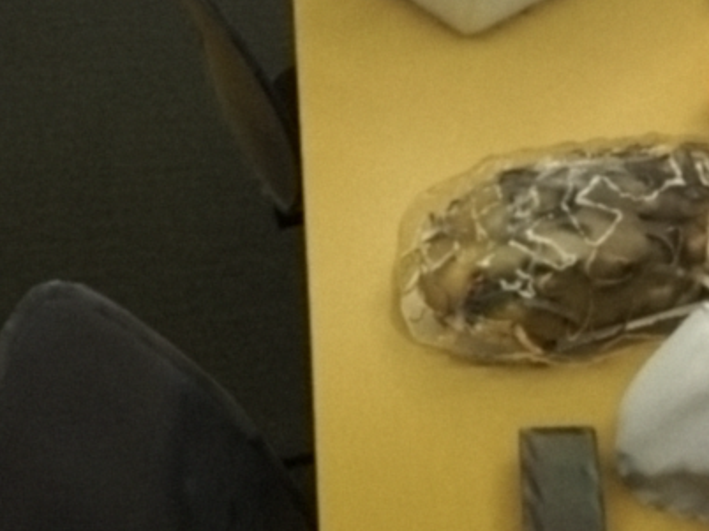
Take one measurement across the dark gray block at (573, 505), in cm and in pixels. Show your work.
Real size ~ 5.0 cm
Endpoints: (522, 508), (603, 504)
Size in pixels = sqrt((603 - 522)**2 + (508 - 504)**2) = 81 px
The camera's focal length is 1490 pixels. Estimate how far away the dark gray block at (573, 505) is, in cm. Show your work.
Depth = focal length * real size / size in pixels = 1490 * 5.0 / 81 = 92.0 cm
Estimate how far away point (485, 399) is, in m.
1.04
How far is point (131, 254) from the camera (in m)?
2.69
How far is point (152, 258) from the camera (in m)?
2.68
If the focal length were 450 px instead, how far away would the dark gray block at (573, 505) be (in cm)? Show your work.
Depth = focal length * real size / size in pixels = 450 * 5.0 / 81 = 27.8 cm
